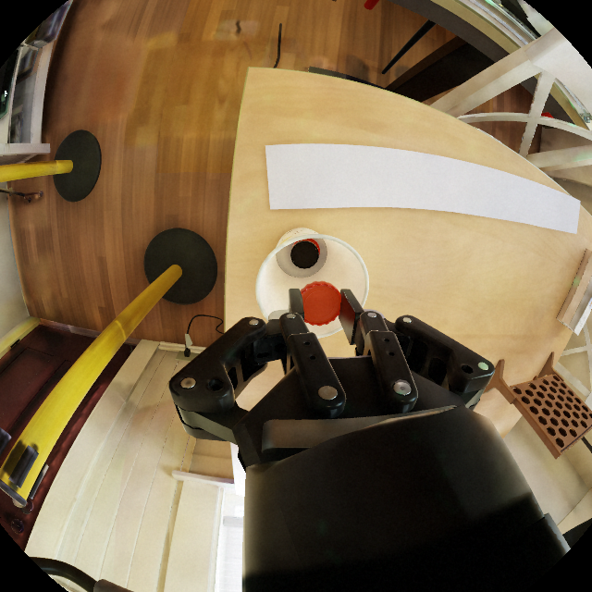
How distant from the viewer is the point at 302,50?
2.269 feet

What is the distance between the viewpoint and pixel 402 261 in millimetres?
310

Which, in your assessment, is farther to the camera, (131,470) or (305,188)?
(131,470)

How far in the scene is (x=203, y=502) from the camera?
535 mm

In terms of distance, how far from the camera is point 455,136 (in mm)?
242

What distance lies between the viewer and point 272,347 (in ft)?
0.40

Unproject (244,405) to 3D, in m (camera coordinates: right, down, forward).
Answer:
(-0.086, 0.183, 0.397)

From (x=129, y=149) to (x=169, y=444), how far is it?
1.16 metres

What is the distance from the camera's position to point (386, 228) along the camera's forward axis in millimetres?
291

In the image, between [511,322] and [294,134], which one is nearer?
[294,134]

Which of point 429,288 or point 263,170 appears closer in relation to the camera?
point 263,170

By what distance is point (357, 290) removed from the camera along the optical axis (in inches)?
8.39

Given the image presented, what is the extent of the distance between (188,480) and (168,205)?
1.01 meters

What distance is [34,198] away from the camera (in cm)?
79.4

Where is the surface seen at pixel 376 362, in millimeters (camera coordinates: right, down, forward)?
(30, 24, 90)

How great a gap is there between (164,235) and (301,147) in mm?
899

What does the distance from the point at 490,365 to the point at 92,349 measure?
2.127 ft
